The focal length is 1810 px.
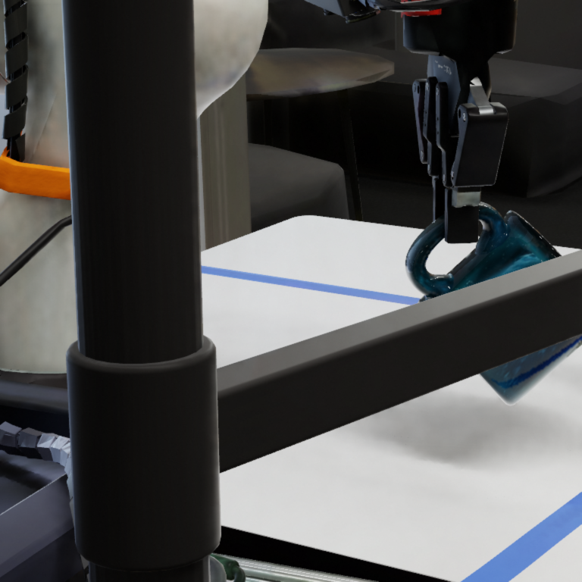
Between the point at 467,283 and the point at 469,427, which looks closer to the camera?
the point at 467,283

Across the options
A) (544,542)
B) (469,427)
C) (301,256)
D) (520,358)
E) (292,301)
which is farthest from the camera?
(301,256)

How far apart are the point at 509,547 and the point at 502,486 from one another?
10.0 centimetres

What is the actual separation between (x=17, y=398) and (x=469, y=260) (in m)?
0.459

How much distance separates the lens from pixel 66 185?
91.9 centimetres

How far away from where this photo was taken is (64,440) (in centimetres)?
73.7

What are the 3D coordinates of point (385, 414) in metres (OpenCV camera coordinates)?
(0.071, 0.092, 1.353)

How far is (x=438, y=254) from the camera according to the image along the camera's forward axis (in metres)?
1.810

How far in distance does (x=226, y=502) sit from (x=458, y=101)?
303 millimetres

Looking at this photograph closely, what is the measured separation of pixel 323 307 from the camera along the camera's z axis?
64.37 inches

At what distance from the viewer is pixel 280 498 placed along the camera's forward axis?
47.17 inches

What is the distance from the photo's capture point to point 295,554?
1.129 m

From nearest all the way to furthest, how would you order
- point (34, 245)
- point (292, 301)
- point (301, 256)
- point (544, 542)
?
point (34, 245)
point (544, 542)
point (292, 301)
point (301, 256)

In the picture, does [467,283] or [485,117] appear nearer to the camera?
[485,117]

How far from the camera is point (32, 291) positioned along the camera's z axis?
945 millimetres

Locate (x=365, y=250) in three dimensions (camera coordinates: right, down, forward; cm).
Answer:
(7.6, -4.1, 183.1)

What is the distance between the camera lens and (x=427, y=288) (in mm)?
1209

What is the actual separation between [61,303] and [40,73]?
12.3 cm

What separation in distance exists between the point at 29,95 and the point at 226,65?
0.104 metres

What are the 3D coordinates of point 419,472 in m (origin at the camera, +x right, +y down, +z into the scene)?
(0.088, 0.124, 1.237)

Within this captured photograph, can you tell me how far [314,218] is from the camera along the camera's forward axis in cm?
197.2

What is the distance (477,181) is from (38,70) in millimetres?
358

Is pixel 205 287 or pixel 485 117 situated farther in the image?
pixel 205 287
